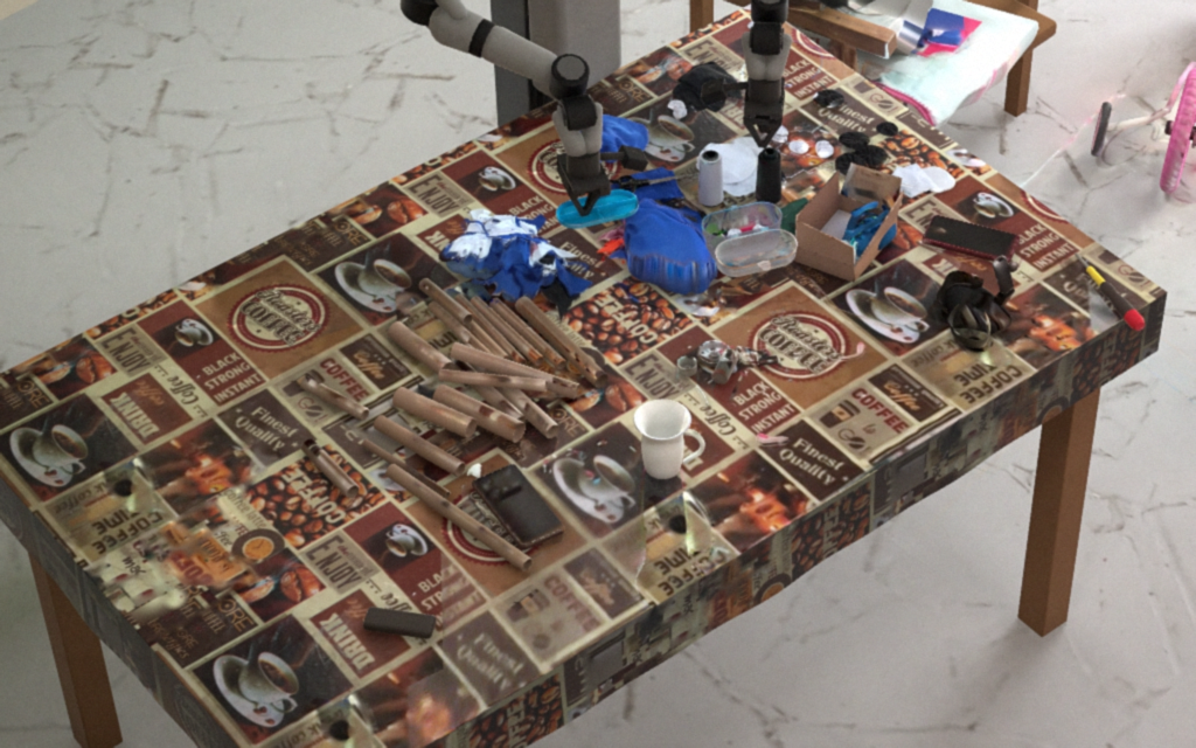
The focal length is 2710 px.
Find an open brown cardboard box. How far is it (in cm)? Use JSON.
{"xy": [836, 260], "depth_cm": 470.6}
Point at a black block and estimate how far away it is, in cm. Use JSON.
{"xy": [374, 623], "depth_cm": 415.5}
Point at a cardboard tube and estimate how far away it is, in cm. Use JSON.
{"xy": [419, 492], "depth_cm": 435.1}
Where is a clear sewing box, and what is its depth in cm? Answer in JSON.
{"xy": [762, 243], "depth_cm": 474.9}
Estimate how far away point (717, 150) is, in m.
4.983
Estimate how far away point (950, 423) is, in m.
4.466
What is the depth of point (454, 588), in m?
4.228
